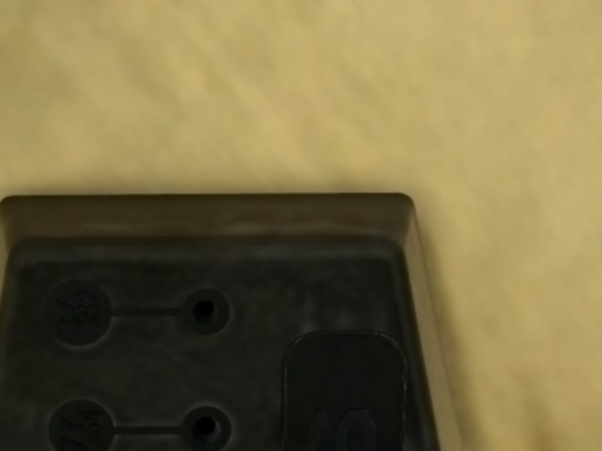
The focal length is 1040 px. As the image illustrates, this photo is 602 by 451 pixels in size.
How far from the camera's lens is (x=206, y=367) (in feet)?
0.438

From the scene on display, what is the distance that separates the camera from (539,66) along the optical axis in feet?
0.458

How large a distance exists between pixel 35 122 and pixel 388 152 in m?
0.048

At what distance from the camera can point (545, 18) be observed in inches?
5.39

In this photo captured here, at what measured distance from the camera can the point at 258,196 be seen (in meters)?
0.142

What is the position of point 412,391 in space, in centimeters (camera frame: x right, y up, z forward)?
(1.4, -2.2, 13.7)

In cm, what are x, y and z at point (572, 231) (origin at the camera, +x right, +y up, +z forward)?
(3.8, -0.1, 15.0)

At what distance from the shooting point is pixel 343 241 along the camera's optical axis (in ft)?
0.434

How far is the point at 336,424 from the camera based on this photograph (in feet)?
0.449

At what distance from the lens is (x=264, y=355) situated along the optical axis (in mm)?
134

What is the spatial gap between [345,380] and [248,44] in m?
0.045

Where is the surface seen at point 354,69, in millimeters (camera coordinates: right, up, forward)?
(7, 20, 137)

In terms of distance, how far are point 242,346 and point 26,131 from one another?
4.0 cm

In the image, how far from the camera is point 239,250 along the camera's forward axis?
131 mm

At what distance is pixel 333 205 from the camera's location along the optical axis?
0.140 m
